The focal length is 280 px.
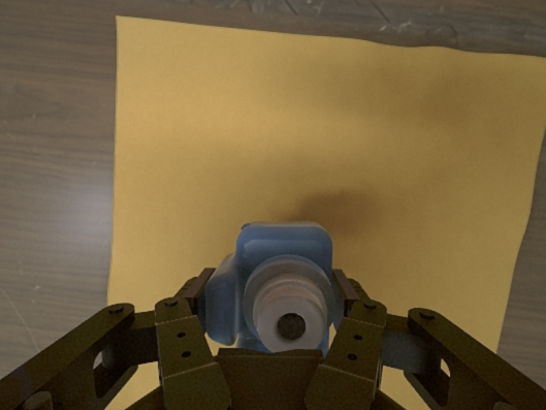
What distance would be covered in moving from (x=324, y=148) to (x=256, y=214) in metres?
0.068

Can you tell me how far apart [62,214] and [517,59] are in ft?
1.110

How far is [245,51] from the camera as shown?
0.190 metres

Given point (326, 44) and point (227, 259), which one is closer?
point (227, 259)

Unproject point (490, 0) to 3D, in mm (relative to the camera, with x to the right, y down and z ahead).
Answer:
(144, -135, 186)

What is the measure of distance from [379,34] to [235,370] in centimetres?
21.3

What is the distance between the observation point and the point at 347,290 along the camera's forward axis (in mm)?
121

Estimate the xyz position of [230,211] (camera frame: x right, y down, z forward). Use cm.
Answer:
(-3.1, 0.5, 20.4)

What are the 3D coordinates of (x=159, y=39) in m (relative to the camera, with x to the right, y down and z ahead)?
(-0.078, -0.113, 0.190)

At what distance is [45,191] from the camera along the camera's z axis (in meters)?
0.204

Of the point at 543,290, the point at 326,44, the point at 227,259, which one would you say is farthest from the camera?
the point at 543,290

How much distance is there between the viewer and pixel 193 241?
0.206m

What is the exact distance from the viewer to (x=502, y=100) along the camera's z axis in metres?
0.193

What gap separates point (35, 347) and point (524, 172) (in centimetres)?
39.4

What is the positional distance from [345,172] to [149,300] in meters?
0.176

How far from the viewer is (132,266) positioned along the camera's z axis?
209 mm

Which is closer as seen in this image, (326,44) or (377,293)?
(326,44)

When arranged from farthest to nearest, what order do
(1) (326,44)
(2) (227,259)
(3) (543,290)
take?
(3) (543,290)
(1) (326,44)
(2) (227,259)

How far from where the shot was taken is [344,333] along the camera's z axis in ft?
0.263

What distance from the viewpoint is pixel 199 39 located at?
190 mm

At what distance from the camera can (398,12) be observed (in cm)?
18.7

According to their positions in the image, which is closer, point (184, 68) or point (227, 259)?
point (227, 259)

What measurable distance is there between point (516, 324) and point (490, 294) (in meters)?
0.033
